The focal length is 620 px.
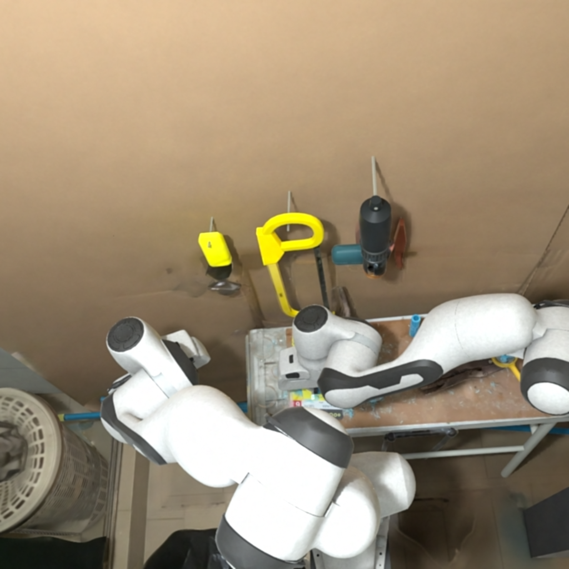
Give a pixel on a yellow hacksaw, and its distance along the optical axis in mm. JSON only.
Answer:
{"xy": [274, 243], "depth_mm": 1156}

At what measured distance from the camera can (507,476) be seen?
81.16 inches

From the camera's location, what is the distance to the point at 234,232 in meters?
1.249

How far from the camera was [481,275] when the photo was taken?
4.830 feet

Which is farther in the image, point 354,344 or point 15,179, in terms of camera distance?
point 354,344

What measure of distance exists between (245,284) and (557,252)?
27.89 inches

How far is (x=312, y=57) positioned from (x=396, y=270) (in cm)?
68.9

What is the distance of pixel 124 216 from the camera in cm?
116.1

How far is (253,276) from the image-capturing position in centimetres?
143.1

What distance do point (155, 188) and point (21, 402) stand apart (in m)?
1.050

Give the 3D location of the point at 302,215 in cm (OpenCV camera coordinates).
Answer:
(3.0, -12.0, 108.2)

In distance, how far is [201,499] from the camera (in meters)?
2.158

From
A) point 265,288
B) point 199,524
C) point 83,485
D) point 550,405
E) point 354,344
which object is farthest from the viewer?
point 199,524

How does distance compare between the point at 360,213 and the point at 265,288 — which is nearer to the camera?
the point at 360,213

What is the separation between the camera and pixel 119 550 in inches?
76.95

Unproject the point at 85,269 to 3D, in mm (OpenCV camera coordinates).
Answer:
(-423, -33, 1324)

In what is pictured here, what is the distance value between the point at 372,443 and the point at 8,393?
1.197 meters

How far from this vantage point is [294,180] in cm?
111.9
